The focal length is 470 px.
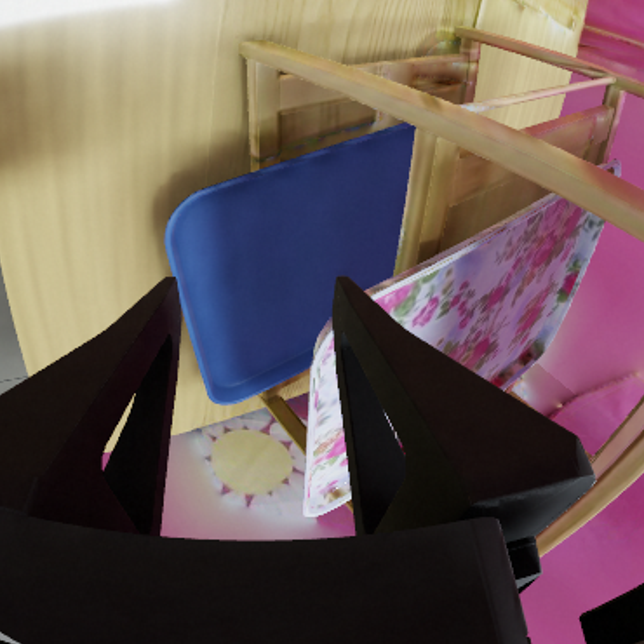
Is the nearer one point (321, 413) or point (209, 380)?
point (321, 413)

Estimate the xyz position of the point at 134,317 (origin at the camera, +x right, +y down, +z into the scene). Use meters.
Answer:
(-0.036, 0.000, 0.087)

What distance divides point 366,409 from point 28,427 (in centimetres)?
7.3

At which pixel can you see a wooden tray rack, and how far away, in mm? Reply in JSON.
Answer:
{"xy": [449, 180], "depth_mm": 188}

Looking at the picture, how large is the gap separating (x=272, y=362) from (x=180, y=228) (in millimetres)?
188

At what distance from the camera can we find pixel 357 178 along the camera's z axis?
0.351 metres

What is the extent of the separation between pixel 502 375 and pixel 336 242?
0.654 feet

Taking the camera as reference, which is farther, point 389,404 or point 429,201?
point 429,201

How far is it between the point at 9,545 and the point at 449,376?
0.063m

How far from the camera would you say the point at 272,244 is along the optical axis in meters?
0.343

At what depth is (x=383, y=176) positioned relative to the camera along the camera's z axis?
36.7 cm

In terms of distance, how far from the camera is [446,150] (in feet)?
0.573

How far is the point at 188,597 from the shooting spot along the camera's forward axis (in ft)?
0.133

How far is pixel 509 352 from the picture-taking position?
1.295 ft

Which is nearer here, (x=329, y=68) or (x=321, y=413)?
(x=329, y=68)

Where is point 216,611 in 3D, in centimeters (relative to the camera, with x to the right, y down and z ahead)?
(-0.9, 3.0, 4.0)

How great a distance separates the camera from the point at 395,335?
8.5cm

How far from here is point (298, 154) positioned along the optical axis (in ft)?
1.024
